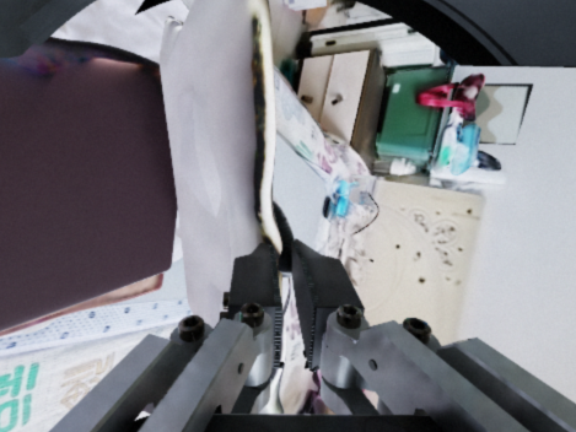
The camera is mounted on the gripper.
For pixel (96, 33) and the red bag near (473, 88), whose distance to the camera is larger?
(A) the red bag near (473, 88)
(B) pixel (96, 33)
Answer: (A)
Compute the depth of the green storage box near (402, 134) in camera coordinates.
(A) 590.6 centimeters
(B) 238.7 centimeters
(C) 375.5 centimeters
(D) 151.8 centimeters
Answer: (D)
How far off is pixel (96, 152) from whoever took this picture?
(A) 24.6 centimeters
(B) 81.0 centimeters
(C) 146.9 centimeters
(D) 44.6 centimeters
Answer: (A)
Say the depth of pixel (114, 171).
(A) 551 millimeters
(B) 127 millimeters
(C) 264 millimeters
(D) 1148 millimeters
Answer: (C)
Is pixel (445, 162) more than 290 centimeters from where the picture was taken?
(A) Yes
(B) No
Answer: (B)
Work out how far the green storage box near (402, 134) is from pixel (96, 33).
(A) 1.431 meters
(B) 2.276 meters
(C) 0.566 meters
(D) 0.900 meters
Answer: (A)
